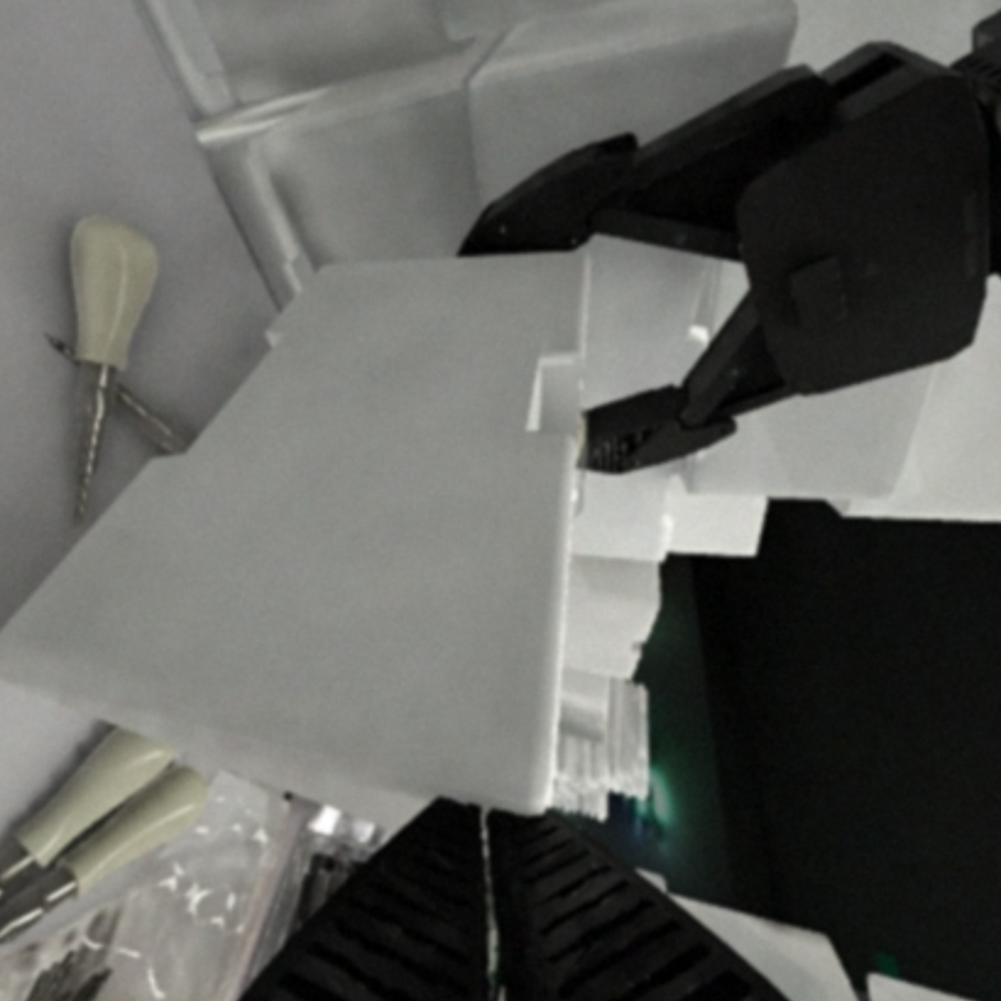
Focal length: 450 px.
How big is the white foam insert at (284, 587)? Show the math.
Real span ≈ 16.6 cm
Opposite edges: (264, 783), (317, 271)
Span in pixels = √((317 - 264)² + (783 - 271)²) = 515 px
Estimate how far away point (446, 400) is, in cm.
11.3
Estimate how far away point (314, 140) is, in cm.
21.2
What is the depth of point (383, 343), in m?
0.14
